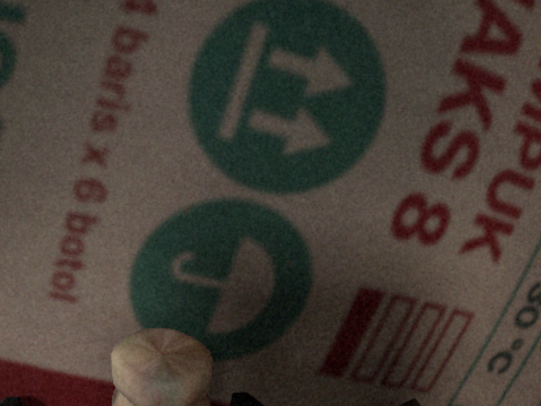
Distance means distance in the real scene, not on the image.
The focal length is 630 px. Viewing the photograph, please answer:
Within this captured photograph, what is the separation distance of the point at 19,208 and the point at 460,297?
0.273ft

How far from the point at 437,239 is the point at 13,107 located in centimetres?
7.6

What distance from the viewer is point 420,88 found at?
10.2cm

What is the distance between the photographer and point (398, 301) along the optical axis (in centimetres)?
11.7

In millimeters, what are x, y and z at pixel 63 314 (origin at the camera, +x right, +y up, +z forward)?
(-35, -19, 102)

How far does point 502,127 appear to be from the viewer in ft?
0.355

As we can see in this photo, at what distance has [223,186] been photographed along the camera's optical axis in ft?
0.328

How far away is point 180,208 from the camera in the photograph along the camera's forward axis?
3.93 inches

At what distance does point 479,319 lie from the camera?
4.89 inches

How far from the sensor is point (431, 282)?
11.7 cm

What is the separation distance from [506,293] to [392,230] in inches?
1.27

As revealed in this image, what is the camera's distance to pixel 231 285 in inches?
4.23

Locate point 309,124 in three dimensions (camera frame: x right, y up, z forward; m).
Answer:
(0.006, 0.012, 0.100)

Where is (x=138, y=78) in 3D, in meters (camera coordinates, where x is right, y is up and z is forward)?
(-0.019, 0.018, 0.090)

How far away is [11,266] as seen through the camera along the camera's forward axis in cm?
9.7
